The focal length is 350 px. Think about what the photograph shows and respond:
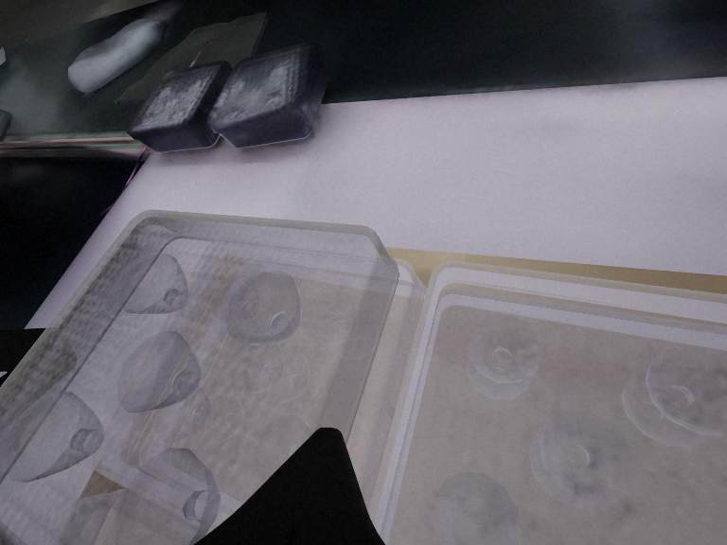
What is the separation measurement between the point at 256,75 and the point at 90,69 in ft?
1.62

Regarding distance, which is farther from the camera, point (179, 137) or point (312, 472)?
point (179, 137)

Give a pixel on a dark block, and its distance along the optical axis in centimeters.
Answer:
(250, 109), 33.8 centimeters

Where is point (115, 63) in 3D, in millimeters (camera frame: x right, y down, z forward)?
(-446, -374, 620)

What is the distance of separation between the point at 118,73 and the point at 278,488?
2.672 ft

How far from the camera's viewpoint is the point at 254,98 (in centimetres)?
34.5

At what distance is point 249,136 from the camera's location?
35.3cm

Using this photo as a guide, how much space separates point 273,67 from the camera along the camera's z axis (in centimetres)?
36.4

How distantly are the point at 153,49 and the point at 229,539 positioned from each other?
32.40 inches

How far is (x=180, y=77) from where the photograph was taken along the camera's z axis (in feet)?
1.40

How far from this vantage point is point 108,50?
2.143 ft

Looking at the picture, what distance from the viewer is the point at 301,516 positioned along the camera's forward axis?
1.43 inches

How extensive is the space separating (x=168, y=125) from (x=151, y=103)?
0.08 m

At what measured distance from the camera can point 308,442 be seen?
0.06 meters

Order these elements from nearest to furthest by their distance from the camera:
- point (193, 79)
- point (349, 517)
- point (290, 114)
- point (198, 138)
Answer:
1. point (349, 517)
2. point (290, 114)
3. point (198, 138)
4. point (193, 79)

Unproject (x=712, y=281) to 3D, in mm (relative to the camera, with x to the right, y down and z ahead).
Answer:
(126, 3, 125)

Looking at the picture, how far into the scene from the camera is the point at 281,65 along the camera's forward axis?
1.182ft

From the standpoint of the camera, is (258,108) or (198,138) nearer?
(258,108)
